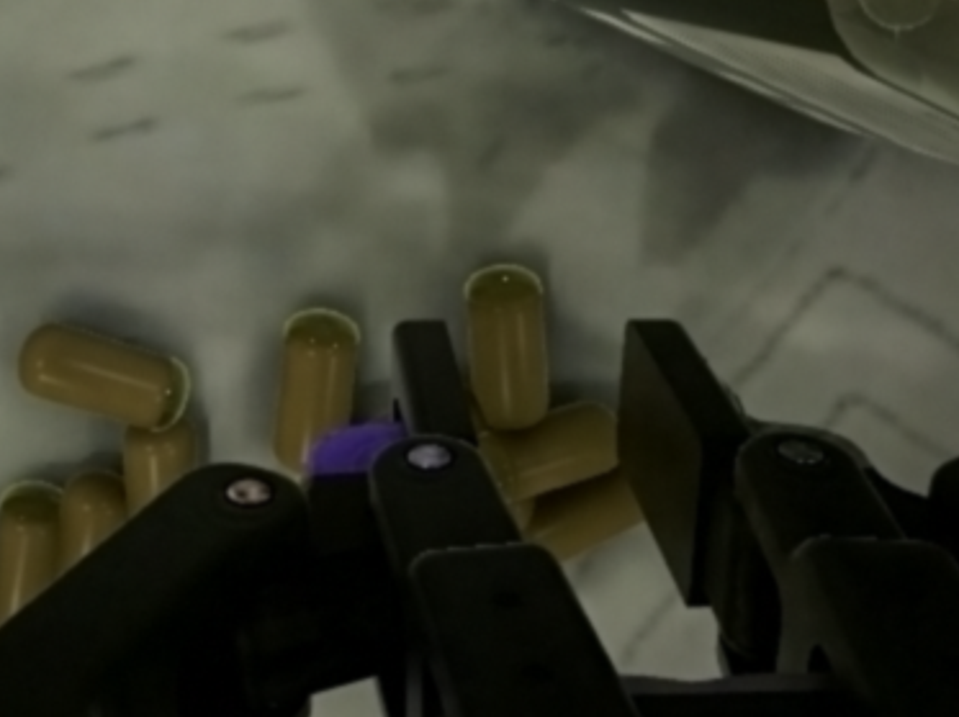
How wide does the hand have to open to take the capsule at 497,304?
Roughly 12 millimeters.
Please, the length of the capsule at 497,304?
Approximately 27 millimeters.
what depth is the capsule at 497,304 at
About 191 millimeters from the camera.
